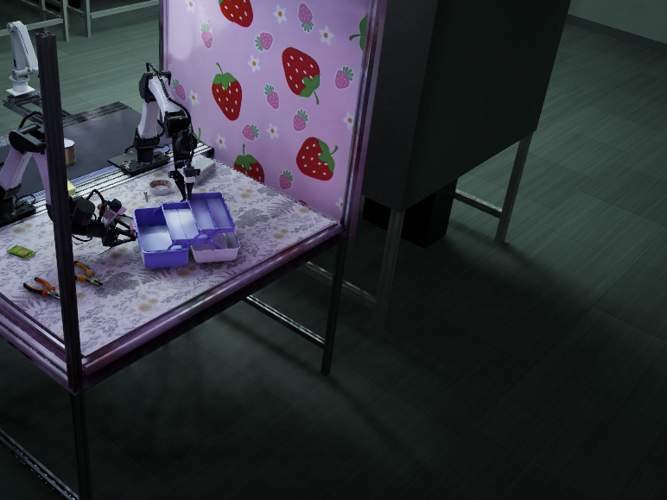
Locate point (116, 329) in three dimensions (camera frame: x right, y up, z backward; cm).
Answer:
(-63.1, -23.1, -240.0)

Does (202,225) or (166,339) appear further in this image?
(202,225)

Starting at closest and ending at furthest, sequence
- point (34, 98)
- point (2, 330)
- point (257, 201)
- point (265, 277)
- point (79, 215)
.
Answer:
point (2, 330), point (79, 215), point (265, 277), point (257, 201), point (34, 98)

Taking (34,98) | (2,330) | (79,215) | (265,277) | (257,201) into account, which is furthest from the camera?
(34,98)

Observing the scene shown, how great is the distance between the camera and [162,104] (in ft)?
9.217

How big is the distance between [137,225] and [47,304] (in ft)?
1.622

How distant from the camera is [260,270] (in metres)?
2.757

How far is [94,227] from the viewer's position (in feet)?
8.646

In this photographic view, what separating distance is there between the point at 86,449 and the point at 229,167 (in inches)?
54.92

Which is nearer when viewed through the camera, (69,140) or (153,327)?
(153,327)

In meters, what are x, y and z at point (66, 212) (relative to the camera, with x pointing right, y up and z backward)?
(-0.632, 0.090, -1.961)

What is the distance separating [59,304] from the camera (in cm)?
246.9

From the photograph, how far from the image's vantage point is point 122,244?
2.771 m

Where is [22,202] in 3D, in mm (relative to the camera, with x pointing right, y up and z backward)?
(-1079, 164, -2878)

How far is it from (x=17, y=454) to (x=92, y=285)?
670mm

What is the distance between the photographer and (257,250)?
2.832 m

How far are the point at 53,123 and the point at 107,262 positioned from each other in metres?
0.913

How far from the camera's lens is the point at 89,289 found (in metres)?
2.544

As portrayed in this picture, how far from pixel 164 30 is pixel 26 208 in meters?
0.957

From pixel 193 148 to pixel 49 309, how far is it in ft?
2.272

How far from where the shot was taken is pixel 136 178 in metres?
3.163

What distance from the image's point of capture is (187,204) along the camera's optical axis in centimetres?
285.7
